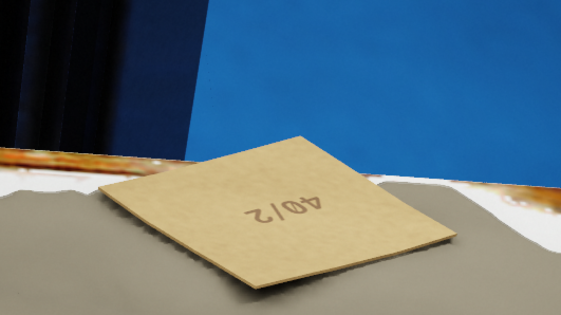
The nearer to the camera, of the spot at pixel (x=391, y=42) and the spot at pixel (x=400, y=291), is the spot at pixel (x=400, y=291).
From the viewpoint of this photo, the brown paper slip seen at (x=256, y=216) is 3.3ft away.
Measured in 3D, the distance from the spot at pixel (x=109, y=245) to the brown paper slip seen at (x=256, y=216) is 0.2ft.
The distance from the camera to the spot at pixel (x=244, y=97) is 8.6ft.
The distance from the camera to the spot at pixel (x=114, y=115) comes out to 5.0ft.
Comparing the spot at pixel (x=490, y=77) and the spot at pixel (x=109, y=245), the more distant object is the spot at pixel (x=490, y=77).
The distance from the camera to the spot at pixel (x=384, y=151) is 8.5ft.
